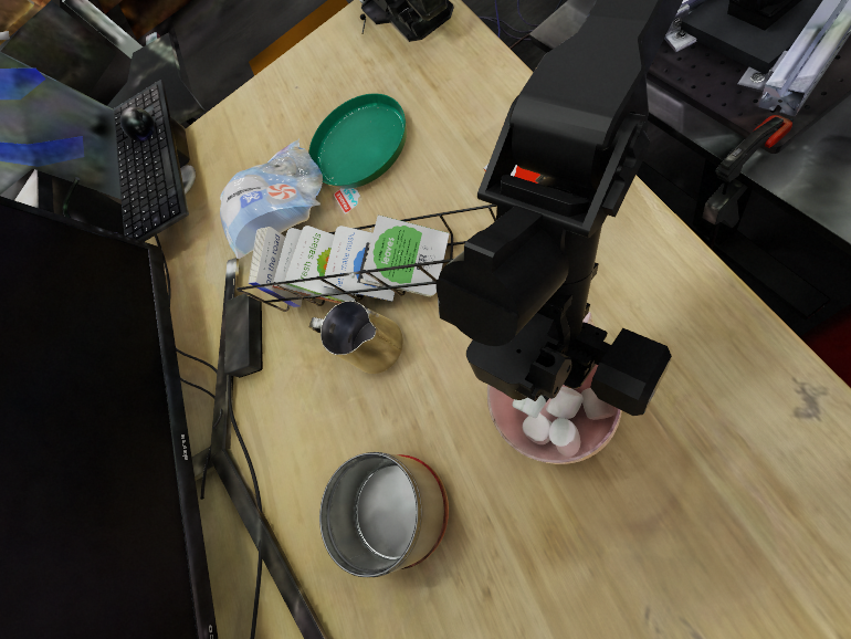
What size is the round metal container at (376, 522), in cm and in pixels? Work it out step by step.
True size ≈ 13.7 cm
Opposite edges: (319, 515), (448, 515)
Size in pixels = 448 - 319 = 129 px
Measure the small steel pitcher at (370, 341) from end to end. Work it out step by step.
True size ≈ 10.9 cm
Opposite edges: (325, 316), (398, 357)
Size in pixels = √((398 - 325)² + (357 - 316)²) = 84 px
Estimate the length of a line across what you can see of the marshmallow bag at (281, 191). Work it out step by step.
True size ≈ 17.7 cm
Opposite edges: (222, 225), (319, 170)
Size in pixels = √((319 - 222)² + (225 - 170)²) = 112 px
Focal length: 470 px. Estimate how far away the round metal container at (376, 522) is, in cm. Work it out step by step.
Depth = focal length · true size / size in pixels = 470 · 13.7 / 129 = 49.9 cm
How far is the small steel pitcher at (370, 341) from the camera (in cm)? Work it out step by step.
Depth = focal length · true size / size in pixels = 470 · 10.9 / 84 = 61.0 cm
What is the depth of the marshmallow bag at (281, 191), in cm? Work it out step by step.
Depth = focal length · true size / size in pixels = 470 · 17.7 / 112 = 74.3 cm
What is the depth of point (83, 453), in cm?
51.3
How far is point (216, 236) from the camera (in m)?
0.859
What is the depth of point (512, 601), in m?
0.474
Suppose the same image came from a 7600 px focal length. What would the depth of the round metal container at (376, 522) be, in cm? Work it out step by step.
Depth = focal length · true size / size in pixels = 7600 · 13.7 / 129 = 807.1 cm
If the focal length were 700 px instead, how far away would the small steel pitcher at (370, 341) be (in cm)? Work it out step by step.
Depth = focal length · true size / size in pixels = 700 · 10.9 / 84 = 90.8 cm
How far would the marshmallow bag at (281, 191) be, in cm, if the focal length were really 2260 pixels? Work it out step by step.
Depth = focal length · true size / size in pixels = 2260 · 17.7 / 112 = 357.2 cm
